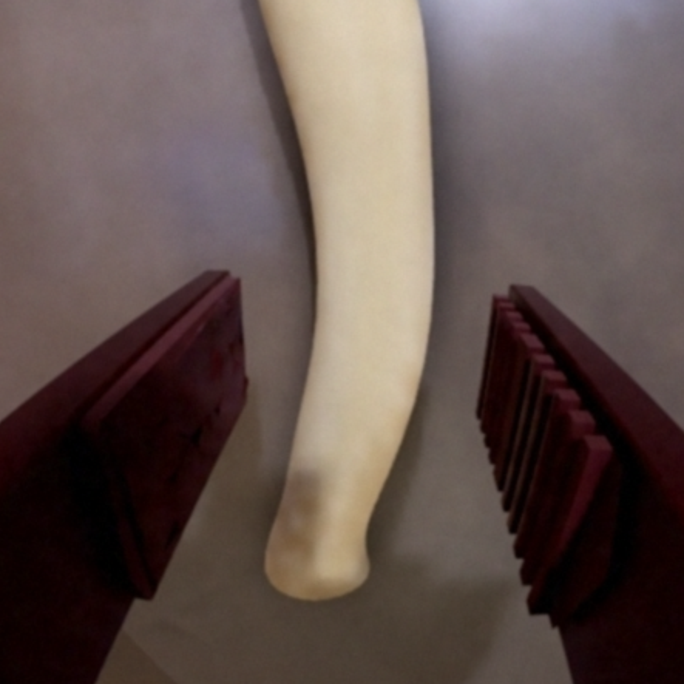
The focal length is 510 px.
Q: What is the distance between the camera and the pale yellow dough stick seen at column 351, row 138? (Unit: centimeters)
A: 8.7 cm
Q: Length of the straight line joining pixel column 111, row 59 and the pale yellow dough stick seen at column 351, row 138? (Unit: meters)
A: 0.070 m
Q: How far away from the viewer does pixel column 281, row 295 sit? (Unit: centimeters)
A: 12.5 cm
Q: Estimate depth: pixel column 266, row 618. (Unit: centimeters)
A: 17.6 cm
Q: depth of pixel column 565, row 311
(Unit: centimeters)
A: 12.1 cm
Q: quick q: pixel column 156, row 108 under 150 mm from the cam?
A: yes
